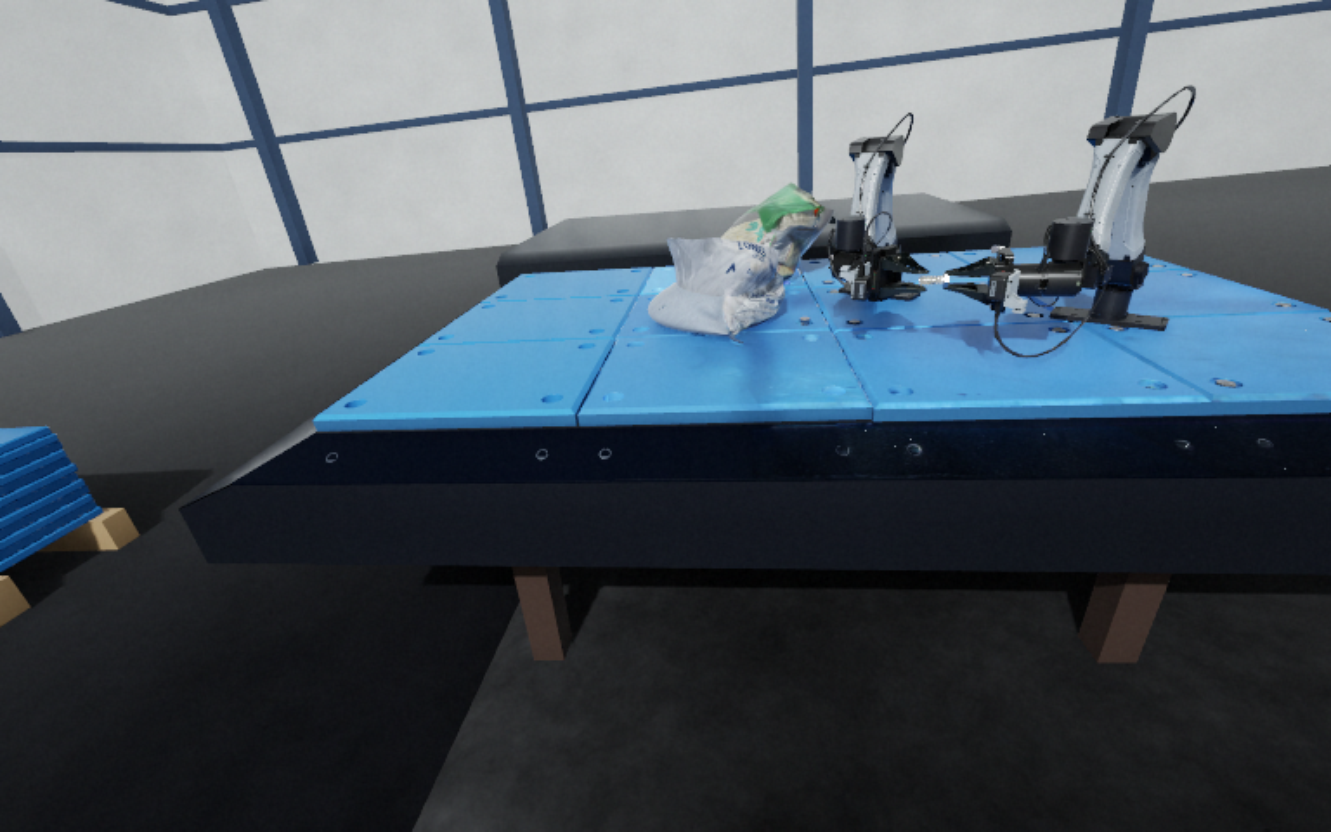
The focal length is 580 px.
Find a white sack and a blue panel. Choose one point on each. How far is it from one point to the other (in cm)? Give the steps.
White sack: at (744, 285), depth: about 128.3 cm
Blue panel: at (960, 357), depth: about 109.5 cm
Offset across the image: about 42.7 cm
Depth offset = 128.3 - 109.5 = 18.8 cm
Distance = sqrt(offset across the image^2 + depth offset^2) = sqrt(42.7^2 + 18.8^2) = 46.7 cm
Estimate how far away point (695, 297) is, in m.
1.310
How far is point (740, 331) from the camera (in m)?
1.333
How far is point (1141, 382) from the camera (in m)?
0.955
